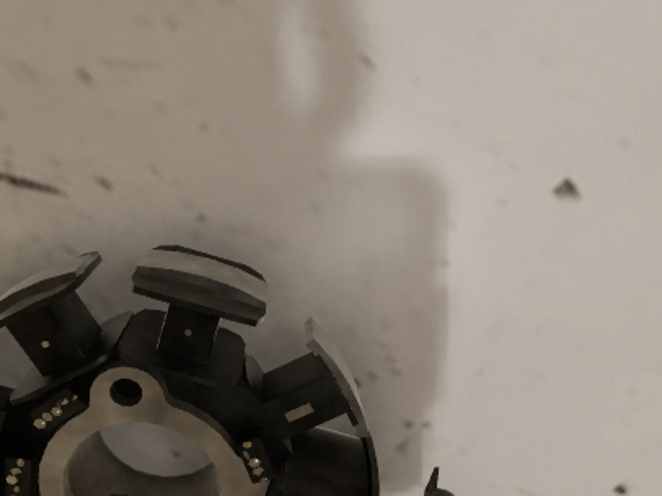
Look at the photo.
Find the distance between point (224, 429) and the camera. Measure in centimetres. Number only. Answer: 10.1
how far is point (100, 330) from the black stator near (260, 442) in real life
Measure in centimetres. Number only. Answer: 3.6
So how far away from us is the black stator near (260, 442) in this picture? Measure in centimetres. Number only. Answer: 9.9
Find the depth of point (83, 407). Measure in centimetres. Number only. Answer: 9.7
